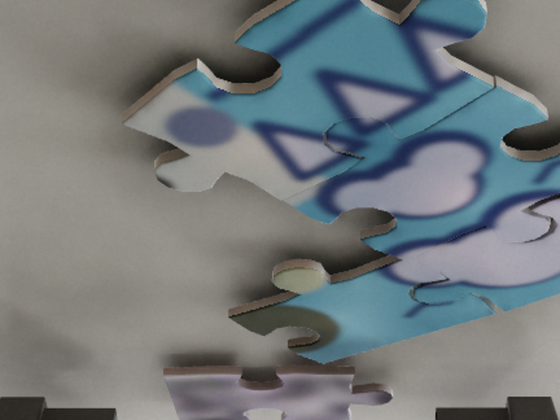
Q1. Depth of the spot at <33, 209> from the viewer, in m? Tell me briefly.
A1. Approximately 0.091 meters.

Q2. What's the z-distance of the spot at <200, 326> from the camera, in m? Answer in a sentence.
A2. Its depth is about 0.111 meters.

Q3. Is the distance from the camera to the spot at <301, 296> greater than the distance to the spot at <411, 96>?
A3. Yes.

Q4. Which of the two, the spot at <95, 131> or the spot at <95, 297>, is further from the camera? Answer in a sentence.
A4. The spot at <95, 297> is the farther one.

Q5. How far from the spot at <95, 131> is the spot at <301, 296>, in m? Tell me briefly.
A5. Around 0.027 meters.

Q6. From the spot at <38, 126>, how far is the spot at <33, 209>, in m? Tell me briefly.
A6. Roughly 0.012 meters.

